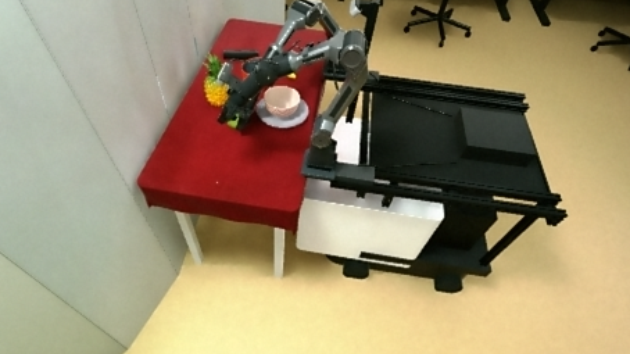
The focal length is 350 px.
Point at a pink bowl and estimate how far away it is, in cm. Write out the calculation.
Pixel: (274, 100)
Opposite edges: (265, 101), (299, 101)
Size in the image = 299 − 265 = 34 px
Real size ≈ 14.3 cm
Distance = focal length × real size / size in the image = 350 × 14.3 / 34 = 147.2 cm
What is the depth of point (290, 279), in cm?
190.2
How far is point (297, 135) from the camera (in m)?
1.442
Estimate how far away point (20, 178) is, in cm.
87.4
